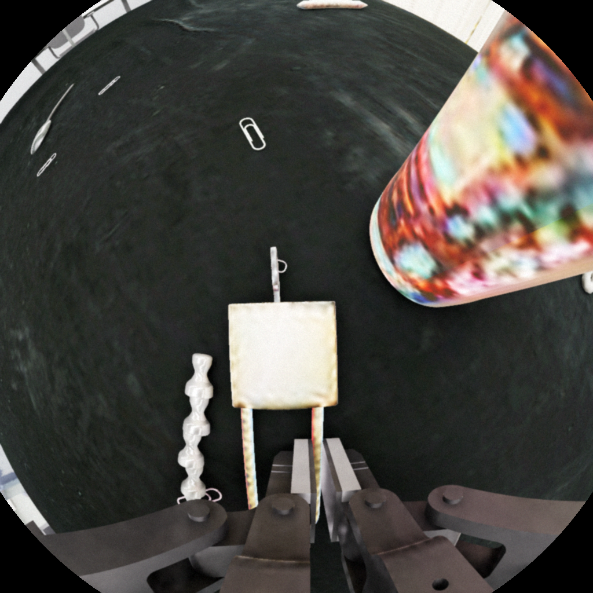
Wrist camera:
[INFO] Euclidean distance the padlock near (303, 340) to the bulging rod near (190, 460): 6.5 cm
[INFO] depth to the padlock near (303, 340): 7.9 cm
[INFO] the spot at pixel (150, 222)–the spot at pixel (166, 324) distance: 5.0 cm
